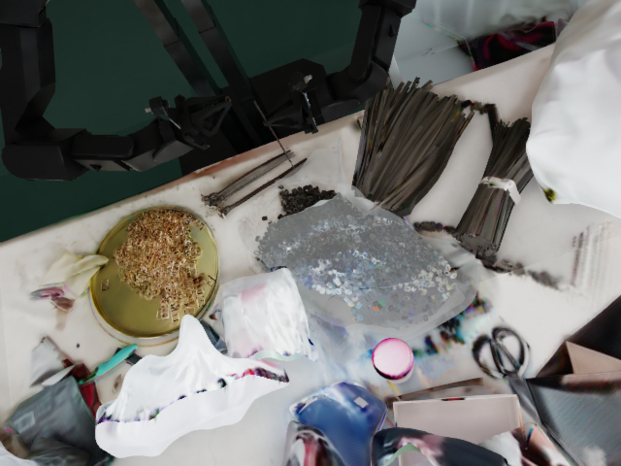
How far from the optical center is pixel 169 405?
112.6 centimetres

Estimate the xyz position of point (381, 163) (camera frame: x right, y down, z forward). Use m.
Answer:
(0.172, -0.167, 1.445)

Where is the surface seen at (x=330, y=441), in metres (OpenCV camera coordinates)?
(0.040, 0.419, 1.204)

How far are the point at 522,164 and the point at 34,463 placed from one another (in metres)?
1.247

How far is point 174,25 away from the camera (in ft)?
4.842

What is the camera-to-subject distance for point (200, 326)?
120.2 cm

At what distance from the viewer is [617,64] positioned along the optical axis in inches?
48.91

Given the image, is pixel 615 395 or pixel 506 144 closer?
pixel 615 395

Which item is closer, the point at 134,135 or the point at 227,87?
the point at 134,135

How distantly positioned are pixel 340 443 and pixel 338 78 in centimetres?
73.7

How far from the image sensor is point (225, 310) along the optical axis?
52.53 inches

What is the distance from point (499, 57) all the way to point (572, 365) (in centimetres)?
105.1

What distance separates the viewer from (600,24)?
134.6cm

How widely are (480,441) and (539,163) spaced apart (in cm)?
57.0

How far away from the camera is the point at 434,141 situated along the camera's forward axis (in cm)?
140.0

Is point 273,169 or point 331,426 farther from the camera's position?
point 273,169

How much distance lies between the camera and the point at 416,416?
1.208 m
